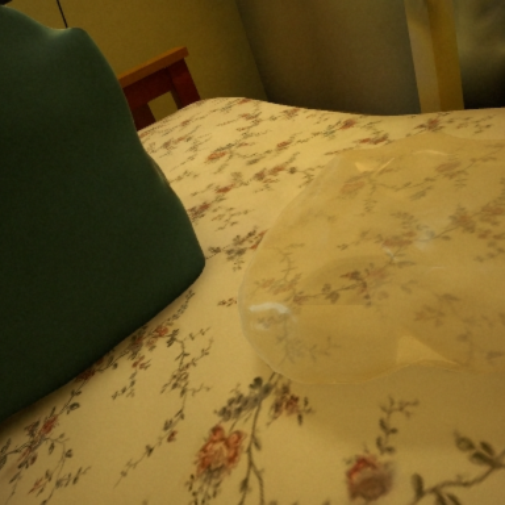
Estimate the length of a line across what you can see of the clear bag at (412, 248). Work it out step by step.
Real size ~ 12.6 cm
Edge pixels: (412, 135), (412, 365)
Apparent size = 365 - 135 = 230 px
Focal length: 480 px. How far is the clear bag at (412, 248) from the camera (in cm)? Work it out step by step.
Distance from the camera = focal length * real size / apparent size = 480 * 12.6 / 230 = 26.3 cm
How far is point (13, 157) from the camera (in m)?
0.381
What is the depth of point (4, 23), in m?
0.379
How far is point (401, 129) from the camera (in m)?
0.622
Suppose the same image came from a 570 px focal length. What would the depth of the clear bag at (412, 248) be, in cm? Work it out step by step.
Distance from the camera = focal length * real size / apparent size = 570 * 12.6 / 230 = 31.2 cm
